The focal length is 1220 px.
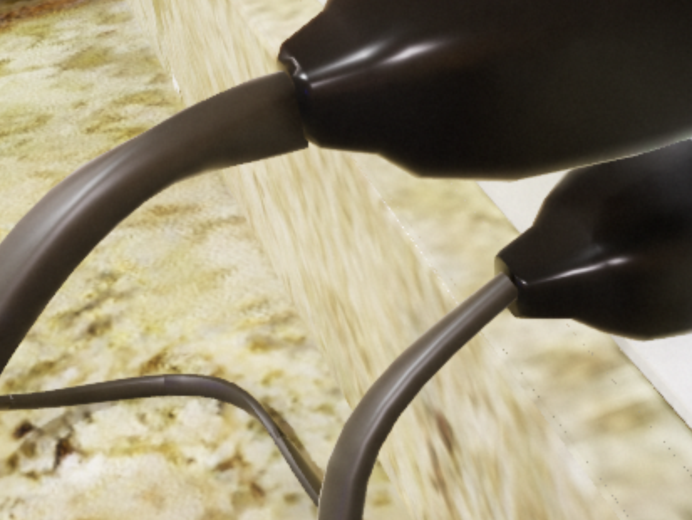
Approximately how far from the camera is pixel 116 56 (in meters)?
0.531

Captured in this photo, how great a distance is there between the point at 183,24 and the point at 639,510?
0.954 ft

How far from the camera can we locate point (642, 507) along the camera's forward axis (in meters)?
0.181

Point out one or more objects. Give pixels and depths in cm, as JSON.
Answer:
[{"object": "power cord", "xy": [356, 433], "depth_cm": 14.4}]

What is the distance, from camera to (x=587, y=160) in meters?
0.115

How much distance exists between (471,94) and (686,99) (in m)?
0.021

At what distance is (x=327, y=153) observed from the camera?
280mm

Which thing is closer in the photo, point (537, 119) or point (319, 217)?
point (537, 119)

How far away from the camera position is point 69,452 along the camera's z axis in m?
0.343

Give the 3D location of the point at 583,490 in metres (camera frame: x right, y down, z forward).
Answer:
(0.036, 0.035, 0.187)

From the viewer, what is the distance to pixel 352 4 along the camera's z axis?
11.3 centimetres

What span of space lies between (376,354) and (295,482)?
5.3 cm

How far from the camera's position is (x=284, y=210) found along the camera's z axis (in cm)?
35.0

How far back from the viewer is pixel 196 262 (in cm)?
40.7

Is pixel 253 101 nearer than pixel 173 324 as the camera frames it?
Yes

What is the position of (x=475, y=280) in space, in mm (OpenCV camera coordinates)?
(24, 4, 226)

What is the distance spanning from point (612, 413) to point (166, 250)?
0.243 meters

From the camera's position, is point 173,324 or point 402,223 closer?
point 402,223
